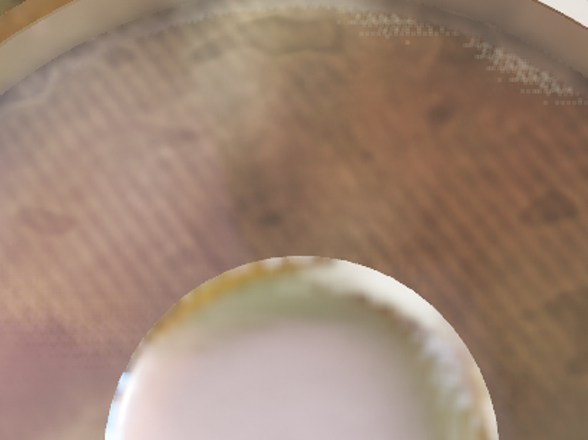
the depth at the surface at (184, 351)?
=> approx. 5.0 in
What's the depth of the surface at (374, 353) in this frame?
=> approx. 4.9 in
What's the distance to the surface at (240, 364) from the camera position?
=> approx. 4.9 in
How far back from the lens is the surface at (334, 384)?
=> approx. 4.9 in
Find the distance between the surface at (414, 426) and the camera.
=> approx. 4.8 in
